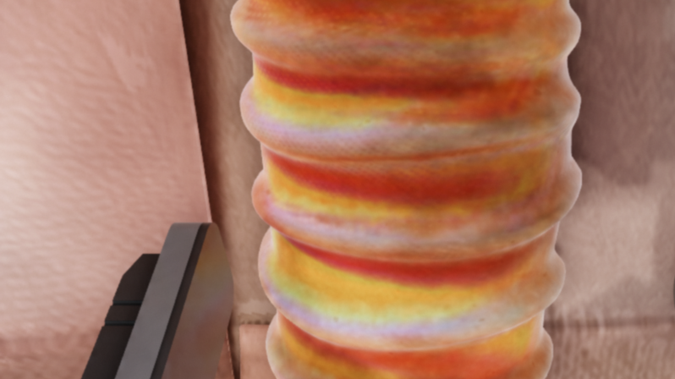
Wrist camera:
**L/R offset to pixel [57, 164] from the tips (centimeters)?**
left 8.1

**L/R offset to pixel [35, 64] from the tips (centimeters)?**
left 8.2

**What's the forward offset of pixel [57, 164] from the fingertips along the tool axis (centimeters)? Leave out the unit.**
1.7

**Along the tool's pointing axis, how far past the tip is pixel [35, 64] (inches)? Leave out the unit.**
1.0

